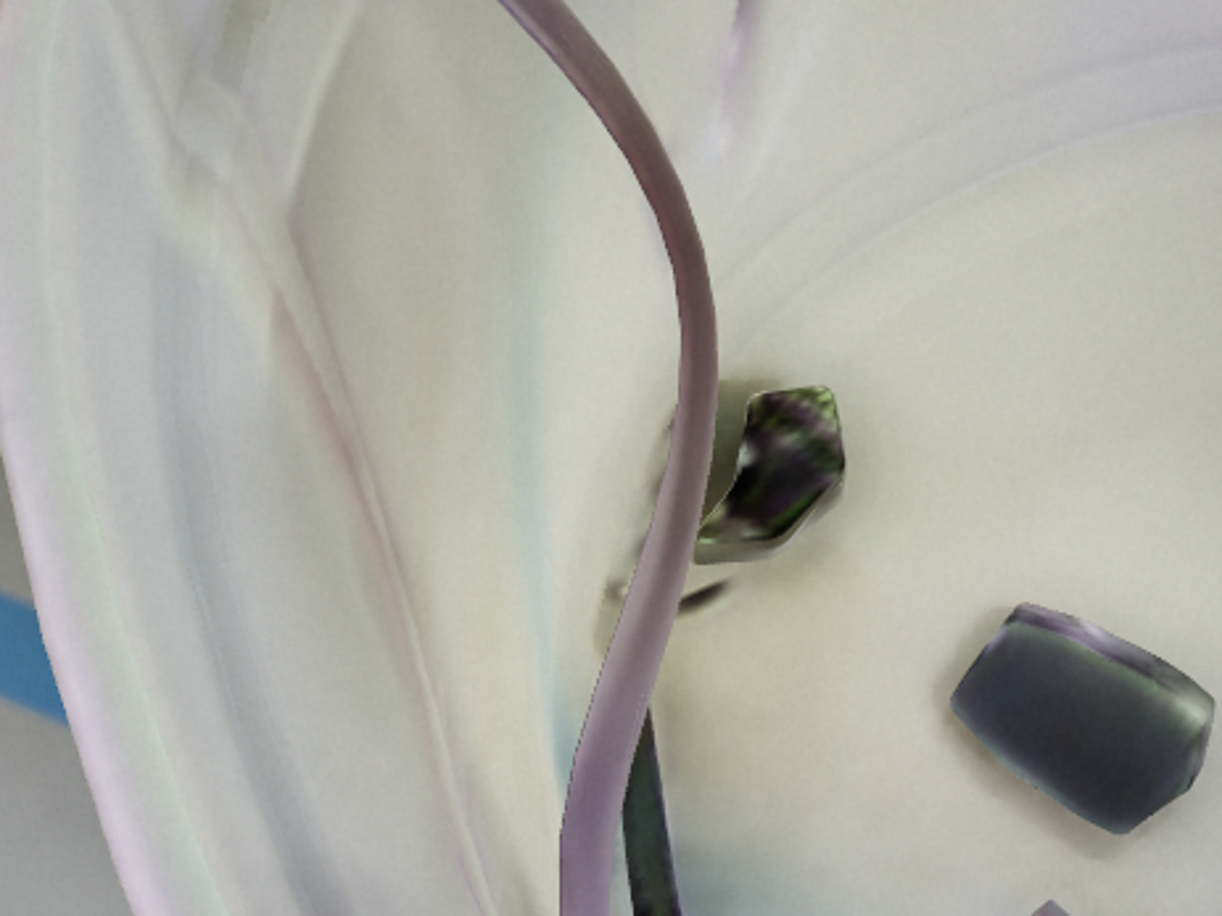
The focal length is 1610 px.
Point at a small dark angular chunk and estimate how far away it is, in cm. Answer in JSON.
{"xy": [753, 513], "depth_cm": 13.1}
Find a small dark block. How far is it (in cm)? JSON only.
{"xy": [1049, 724], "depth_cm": 12.9}
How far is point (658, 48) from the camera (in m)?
0.114
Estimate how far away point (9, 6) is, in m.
0.060
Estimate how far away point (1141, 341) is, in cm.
14.2
